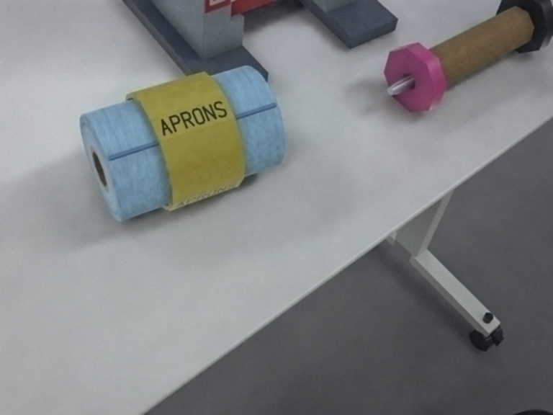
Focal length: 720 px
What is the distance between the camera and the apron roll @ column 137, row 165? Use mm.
409 mm
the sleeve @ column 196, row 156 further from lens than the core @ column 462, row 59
no
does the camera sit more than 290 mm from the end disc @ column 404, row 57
yes
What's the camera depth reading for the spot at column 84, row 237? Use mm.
448 mm
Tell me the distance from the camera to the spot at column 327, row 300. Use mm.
1340 mm
